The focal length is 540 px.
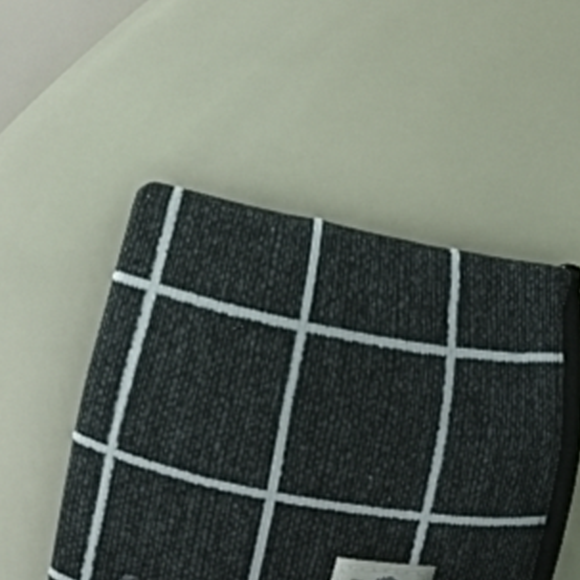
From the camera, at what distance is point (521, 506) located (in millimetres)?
118

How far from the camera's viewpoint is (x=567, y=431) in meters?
0.122

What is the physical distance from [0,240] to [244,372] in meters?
0.088

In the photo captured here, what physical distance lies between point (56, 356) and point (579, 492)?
158 mm

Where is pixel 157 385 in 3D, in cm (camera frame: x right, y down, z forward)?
(-3.0, 2.3, 12.2)

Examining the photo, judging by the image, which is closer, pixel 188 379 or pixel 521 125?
pixel 188 379

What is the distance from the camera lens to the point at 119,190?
0.151 meters

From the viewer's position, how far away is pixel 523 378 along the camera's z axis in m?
0.126

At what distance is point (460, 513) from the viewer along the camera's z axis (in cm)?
11.7

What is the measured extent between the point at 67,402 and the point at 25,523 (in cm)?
4.0

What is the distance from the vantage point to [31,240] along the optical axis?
0.486ft

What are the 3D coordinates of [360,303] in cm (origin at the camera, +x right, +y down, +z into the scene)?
(1.7, 0.3, 12.8)

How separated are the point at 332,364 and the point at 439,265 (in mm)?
38

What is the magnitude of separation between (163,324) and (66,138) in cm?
7.4

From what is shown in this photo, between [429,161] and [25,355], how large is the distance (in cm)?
13.2

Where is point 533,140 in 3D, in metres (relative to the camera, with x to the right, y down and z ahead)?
(0.079, -0.046, 0.157)

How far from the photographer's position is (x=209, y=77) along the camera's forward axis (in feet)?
0.518

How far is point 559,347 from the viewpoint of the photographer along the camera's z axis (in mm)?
129

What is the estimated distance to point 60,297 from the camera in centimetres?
14.6
